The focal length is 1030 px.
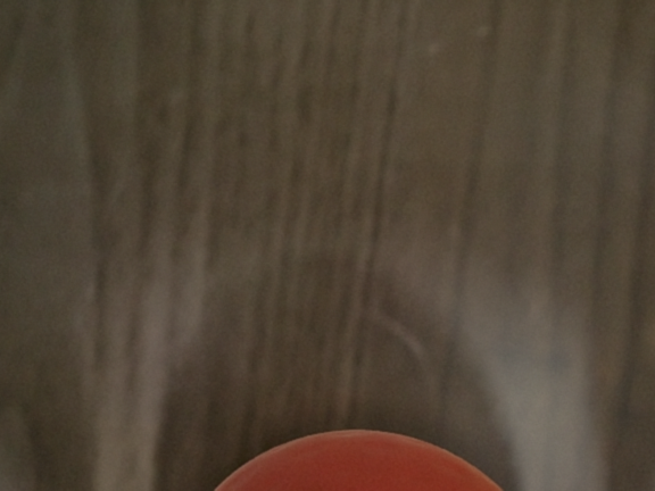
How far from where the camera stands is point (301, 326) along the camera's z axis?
0.558ft

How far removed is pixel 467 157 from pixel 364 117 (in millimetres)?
18

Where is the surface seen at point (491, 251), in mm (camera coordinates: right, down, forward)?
(27, 1, 169)

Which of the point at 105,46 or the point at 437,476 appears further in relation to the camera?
the point at 105,46

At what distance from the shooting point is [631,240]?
16.8cm

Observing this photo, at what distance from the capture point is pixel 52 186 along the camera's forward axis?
0.17 metres

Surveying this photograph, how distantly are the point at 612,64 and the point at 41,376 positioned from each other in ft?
0.35

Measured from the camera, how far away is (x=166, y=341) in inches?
6.73

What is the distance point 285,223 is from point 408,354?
2.9 centimetres

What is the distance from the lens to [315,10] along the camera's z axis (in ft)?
0.55

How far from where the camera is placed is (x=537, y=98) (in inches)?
6.58

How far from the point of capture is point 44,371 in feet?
0.56

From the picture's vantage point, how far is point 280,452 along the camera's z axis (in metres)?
0.15

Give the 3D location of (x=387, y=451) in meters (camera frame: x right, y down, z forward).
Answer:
(0.008, 0.028, 0.143)

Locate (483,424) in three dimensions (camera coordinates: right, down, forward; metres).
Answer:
(0.026, 0.029, 0.171)

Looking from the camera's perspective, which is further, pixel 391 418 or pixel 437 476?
pixel 391 418

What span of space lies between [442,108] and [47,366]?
0.08 metres

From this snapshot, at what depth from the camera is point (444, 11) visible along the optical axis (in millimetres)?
166

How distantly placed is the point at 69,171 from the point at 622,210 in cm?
9.0

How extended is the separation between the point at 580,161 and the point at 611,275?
19 millimetres
